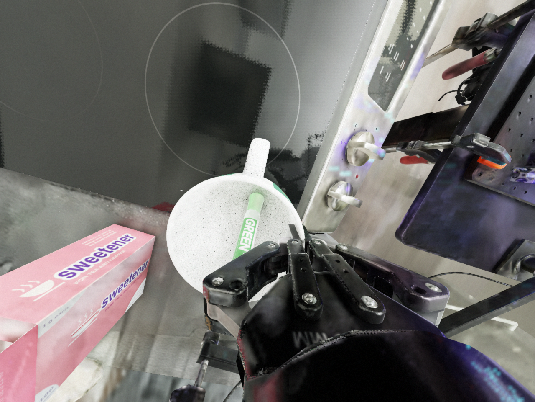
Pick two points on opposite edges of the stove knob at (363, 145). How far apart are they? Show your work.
Actual span ≈ 4.7 cm
Endpoints: (360, 131), (368, 160)
Span in the image = √((368 - 360)² + (160 - 131)²) = 30 px
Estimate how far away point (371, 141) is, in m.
0.241
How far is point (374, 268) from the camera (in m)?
0.102
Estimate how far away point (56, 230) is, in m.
0.264
